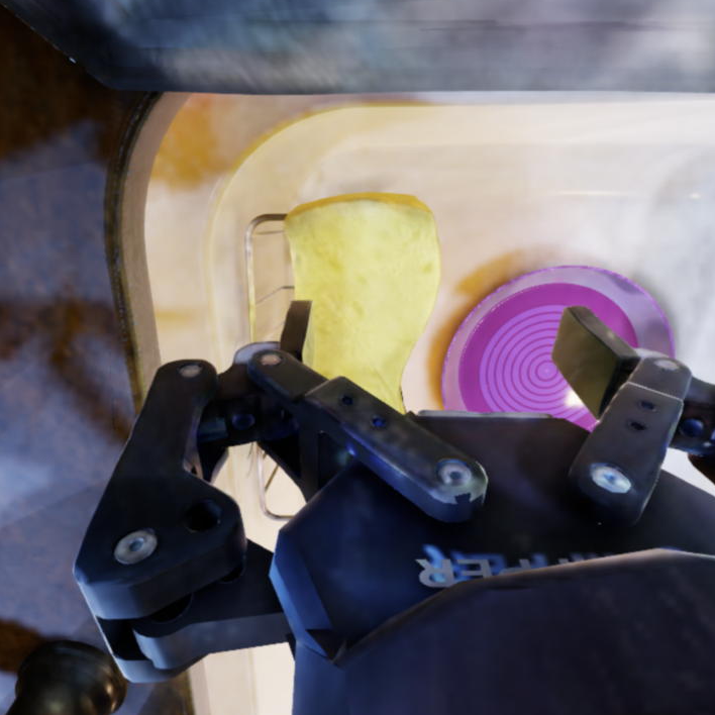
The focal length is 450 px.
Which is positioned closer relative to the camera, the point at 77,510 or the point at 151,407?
the point at 151,407

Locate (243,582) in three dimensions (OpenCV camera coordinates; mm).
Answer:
(-19, 37, 75)

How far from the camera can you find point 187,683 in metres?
0.21

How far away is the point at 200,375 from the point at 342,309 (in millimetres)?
110

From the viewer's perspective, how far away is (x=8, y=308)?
0.15 meters

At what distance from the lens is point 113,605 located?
0.208ft

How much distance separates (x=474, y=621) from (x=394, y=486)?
0.125ft

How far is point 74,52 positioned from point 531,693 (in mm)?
150

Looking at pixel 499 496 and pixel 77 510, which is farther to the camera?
pixel 77 510

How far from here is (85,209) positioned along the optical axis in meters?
0.14

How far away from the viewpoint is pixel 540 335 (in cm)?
38.1

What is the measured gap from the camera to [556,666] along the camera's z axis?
0.114ft

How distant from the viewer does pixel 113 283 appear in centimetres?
15.1

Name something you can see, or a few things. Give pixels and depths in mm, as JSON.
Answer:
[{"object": "wire sponge holder", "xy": [273, 218], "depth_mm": 214}]

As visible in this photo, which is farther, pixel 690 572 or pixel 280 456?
pixel 280 456

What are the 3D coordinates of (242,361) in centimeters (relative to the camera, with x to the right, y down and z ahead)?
(-3.1, 0.1, 12.3)

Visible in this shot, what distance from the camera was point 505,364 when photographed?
390mm
